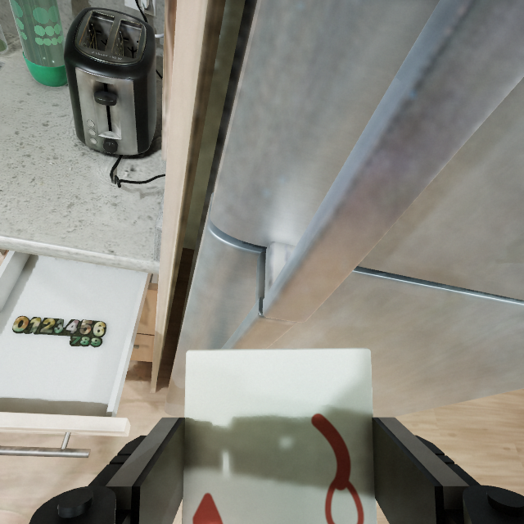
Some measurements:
Operator: From end to end, how long is the black toaster at column 110, row 120? No need to be exact. Reply in plain English.
Robot: Lengthwise, the black toaster at column 110, row 120 comes in at around 0.28 m.
Operator: I'd like to know the width of the black toaster at column 110, row 120. No need to be exact. Reply in plain English.
Robot: From the image, the width of the black toaster at column 110, row 120 is estimated at 0.16 m.
Operator: Let me know the depth of the power cord at column 119, row 181. No need to be exact. Reply in plain English.
Robot: The power cord at column 119, row 181 appears at a camera distance of 0.57 m.
Operator: Between the number magnet at column 83, row 336 and the power cord at column 119, row 181, what's the distance? No need to be exact. Reply in plain English.
Robot: The number magnet at column 83, row 336 and the power cord at column 119, row 181 are 0.30 m apart.
